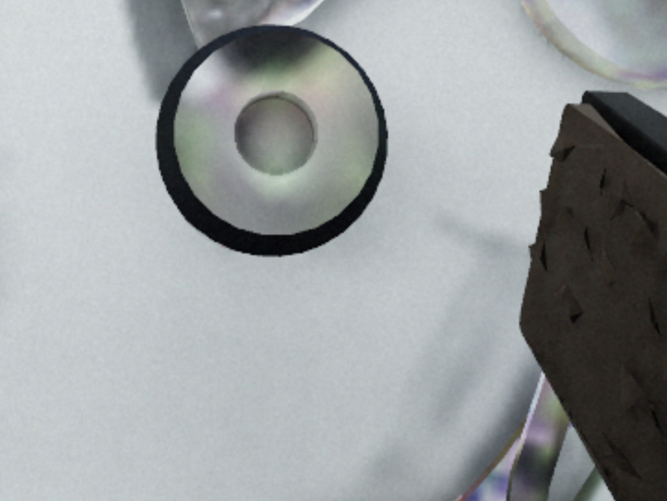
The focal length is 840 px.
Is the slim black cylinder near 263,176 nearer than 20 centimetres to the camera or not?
Yes

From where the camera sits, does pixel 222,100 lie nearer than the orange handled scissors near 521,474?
Yes

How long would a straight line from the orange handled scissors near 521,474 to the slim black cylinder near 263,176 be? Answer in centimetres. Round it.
Approx. 13 centimetres

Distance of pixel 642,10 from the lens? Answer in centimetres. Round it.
Approx. 20 centimetres

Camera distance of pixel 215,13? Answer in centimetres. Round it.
Approx. 19 centimetres

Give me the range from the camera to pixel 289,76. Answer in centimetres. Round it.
Approx. 11 centimetres

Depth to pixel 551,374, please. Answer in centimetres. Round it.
Approx. 8 centimetres

